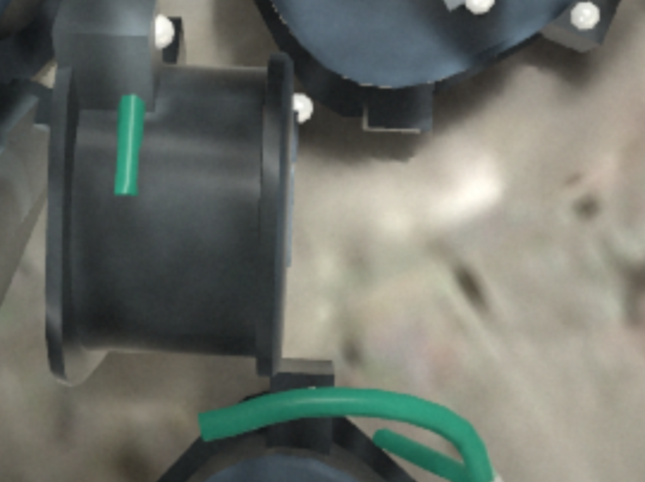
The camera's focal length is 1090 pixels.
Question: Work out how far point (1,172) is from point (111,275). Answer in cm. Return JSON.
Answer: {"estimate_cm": 1.5}

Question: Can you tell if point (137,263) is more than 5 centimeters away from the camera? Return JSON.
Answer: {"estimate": true}

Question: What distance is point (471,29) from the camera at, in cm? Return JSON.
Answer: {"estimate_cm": 10.5}

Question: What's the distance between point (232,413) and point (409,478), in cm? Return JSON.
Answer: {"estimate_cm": 4.0}

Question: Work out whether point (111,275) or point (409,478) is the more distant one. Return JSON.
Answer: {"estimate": "point (409,478)"}

